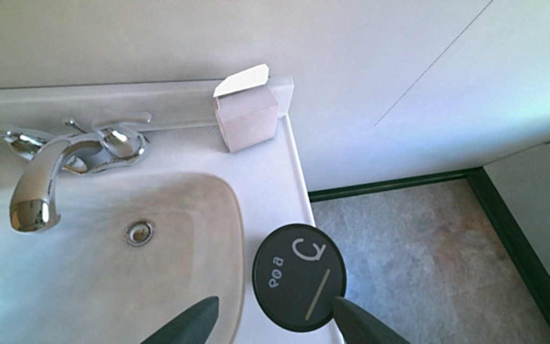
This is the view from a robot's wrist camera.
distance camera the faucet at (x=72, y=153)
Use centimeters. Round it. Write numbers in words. Twenty-three centimetres.
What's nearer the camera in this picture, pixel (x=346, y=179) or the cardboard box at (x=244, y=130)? The cardboard box at (x=244, y=130).
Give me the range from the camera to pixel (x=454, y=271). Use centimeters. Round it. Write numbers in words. One hundred six centimetres.
